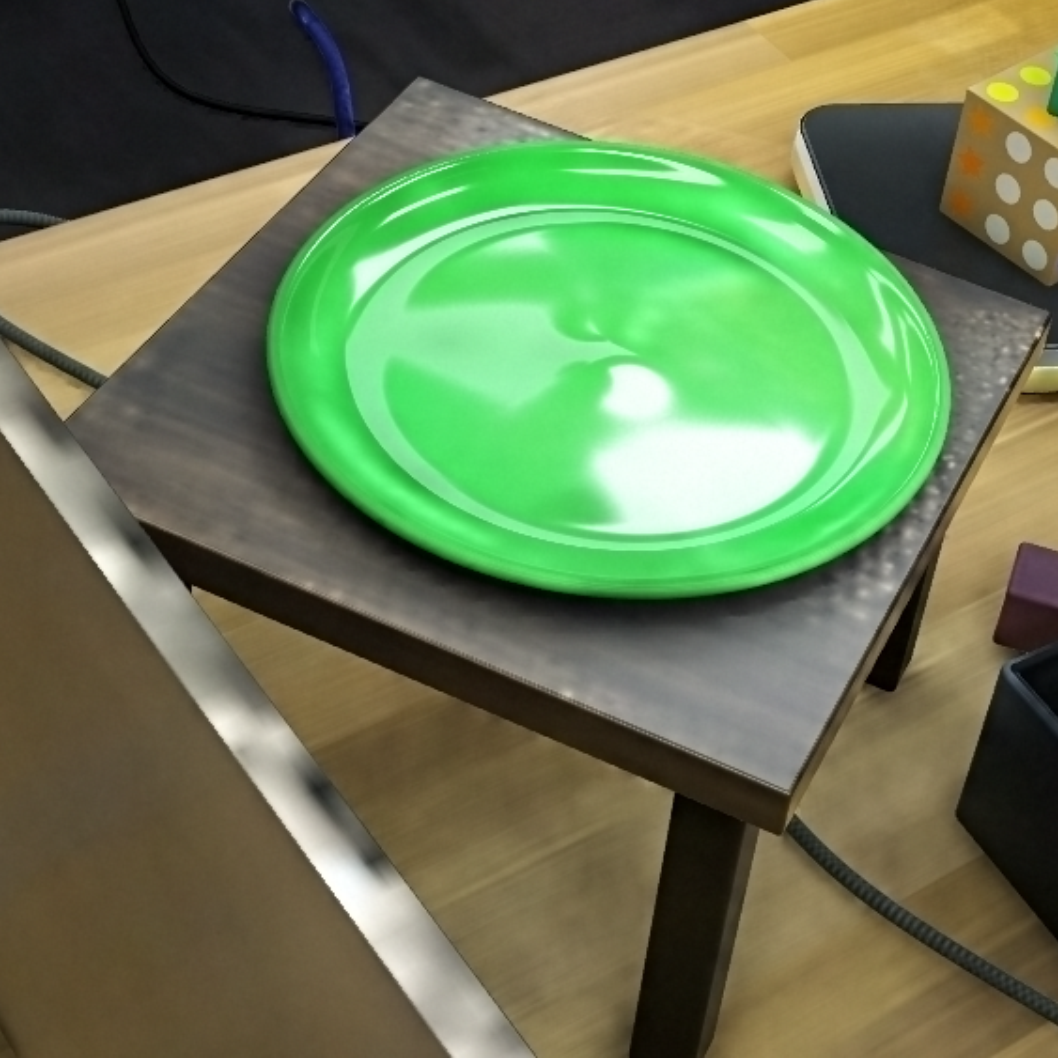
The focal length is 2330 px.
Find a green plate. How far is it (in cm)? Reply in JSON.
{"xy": [465, 382], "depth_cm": 59.0}
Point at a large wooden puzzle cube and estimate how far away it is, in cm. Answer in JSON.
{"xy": [1000, 175], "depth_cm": 84.8}
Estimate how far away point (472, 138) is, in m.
0.674
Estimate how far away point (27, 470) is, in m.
0.359
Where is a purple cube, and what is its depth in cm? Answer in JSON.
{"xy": [1025, 624], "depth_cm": 74.9}
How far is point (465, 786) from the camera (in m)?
0.690
